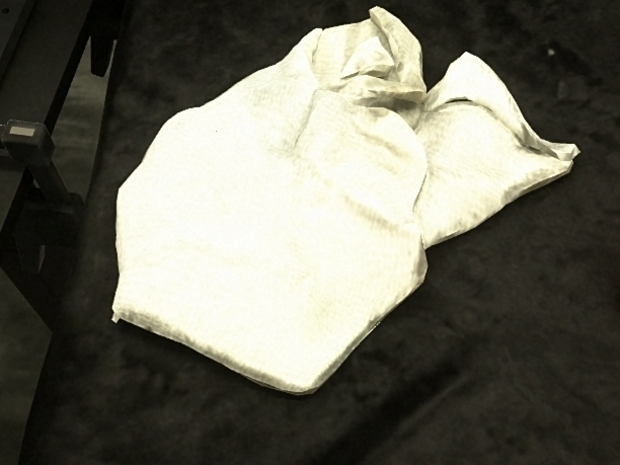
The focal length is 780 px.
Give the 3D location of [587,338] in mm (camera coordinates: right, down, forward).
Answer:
(139, 53, 402)

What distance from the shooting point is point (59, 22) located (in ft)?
2.018

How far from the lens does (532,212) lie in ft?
1.439

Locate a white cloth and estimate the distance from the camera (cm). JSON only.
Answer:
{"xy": [306, 260], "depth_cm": 38.0}

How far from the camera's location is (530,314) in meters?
0.409

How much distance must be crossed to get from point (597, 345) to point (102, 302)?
0.830 ft

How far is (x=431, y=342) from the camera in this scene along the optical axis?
0.401 meters

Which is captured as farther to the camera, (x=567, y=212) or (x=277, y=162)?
(x=567, y=212)

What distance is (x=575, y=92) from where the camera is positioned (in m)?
0.475

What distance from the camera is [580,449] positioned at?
0.377 metres

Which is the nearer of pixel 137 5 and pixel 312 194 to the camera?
pixel 312 194

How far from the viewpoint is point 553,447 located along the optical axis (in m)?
0.377

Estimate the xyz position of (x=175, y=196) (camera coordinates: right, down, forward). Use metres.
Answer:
(-0.071, -0.019, 0.410)

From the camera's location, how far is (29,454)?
370 millimetres

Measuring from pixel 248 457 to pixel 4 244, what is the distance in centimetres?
26.4

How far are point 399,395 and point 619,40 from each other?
272 millimetres

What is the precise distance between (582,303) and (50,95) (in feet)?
1.316

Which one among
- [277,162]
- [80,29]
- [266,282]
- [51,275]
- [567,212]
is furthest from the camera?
[51,275]
